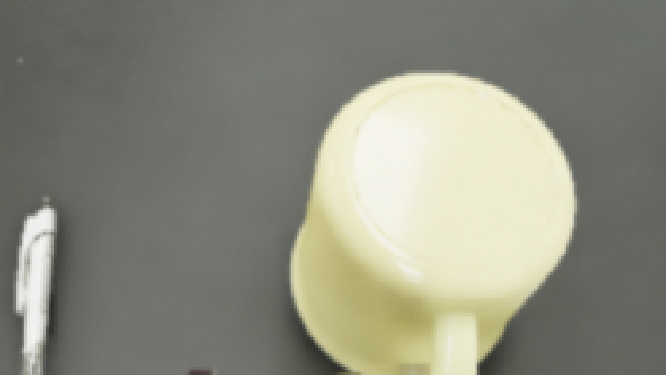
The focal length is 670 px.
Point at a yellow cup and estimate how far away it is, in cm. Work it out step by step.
Pixel: (413, 198)
Endpoints: (315, 177), (530, 294)
Apparent size = √((530 − 315)² + (294 − 177)²) = 245 px
Physical size ≈ 7.4 cm
Depth = focal length × physical size / apparent size = 670 × 7.4 / 245 = 20.2 cm
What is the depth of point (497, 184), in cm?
19.8
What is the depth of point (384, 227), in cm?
19.1
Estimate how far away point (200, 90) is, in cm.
32.3
